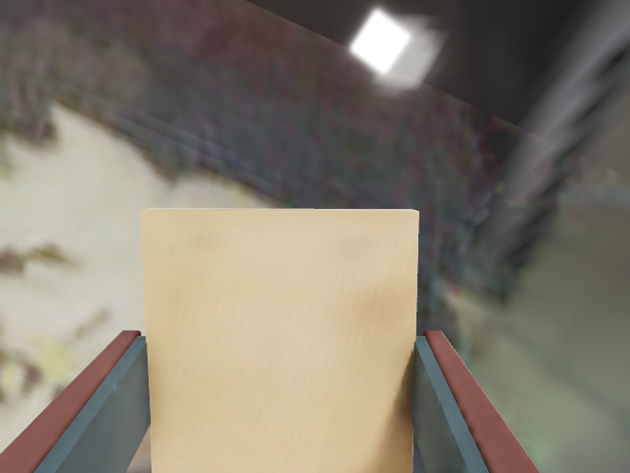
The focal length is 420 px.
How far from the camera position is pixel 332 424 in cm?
9.7

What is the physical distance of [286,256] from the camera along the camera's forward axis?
0.092m

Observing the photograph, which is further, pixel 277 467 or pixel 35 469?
pixel 277 467

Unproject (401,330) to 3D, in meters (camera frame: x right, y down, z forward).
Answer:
(0.019, 0.021, 0.094)

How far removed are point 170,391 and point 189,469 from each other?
2.0 cm

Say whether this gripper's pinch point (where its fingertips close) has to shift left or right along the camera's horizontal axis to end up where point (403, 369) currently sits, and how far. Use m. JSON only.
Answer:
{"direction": "right", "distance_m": 0.028}

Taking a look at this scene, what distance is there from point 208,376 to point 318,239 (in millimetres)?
40

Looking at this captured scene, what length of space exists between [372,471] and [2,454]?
7.4 cm

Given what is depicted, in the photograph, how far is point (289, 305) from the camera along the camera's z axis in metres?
0.093

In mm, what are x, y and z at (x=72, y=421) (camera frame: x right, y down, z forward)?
(-41, 31, 71)

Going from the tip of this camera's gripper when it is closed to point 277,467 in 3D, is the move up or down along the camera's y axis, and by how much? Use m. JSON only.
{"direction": "down", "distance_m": 0.024}

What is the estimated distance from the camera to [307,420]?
0.097 meters

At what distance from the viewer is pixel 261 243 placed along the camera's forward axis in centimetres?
9.2

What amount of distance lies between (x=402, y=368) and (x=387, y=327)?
1.0cm

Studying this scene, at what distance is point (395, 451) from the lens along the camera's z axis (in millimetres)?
98

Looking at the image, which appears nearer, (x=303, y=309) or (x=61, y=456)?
(x=61, y=456)

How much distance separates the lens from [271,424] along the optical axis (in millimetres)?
97

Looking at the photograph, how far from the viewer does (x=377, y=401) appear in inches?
3.79

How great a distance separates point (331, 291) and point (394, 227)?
0.065 ft

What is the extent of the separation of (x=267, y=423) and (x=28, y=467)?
0.158 ft

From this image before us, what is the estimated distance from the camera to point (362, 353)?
95mm

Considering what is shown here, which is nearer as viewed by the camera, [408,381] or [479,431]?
[479,431]

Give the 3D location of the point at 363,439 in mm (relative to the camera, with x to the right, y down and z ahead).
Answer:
(11, 47, 97)

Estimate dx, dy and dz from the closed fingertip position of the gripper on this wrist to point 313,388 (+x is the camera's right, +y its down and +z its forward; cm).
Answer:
(0.7, 0.4, -1.0)

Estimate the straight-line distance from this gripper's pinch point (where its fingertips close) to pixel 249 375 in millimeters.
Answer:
12
